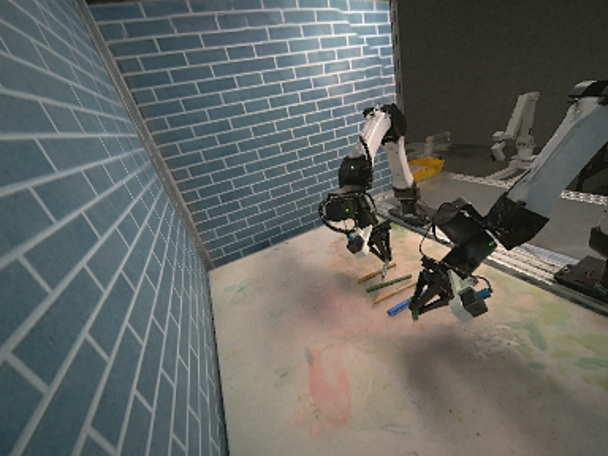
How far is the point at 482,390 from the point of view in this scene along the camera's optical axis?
38.5 cm

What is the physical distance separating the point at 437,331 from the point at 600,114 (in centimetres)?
45.4

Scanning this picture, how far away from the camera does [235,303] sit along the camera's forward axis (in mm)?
795

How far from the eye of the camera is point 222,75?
2.928 ft

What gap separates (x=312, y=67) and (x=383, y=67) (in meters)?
0.342

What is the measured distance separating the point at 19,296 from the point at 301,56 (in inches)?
40.51

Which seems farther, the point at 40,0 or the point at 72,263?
the point at 40,0

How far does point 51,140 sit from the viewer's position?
33.3 centimetres

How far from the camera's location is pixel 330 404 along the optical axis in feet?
1.468

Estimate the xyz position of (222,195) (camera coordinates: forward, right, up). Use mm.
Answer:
(1019, -287, 124)

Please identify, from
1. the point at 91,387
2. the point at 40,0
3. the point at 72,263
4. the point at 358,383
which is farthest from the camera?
the point at 40,0

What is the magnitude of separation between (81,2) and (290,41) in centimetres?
55.7

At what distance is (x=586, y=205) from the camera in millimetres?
741

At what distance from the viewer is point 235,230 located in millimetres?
1082

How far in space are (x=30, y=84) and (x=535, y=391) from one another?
0.805m

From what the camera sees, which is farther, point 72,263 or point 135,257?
point 135,257

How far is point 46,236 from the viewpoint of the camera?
257 millimetres

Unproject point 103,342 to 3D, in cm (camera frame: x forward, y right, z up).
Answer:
(27.0, -18.2, -10.8)

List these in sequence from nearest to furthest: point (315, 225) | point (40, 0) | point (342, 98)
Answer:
point (40, 0), point (342, 98), point (315, 225)

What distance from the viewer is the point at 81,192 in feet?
1.147

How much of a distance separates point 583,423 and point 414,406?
0.765ft

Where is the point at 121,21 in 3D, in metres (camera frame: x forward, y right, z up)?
(0.786, -0.488, 0.574)

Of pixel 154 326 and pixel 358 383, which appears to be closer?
pixel 154 326
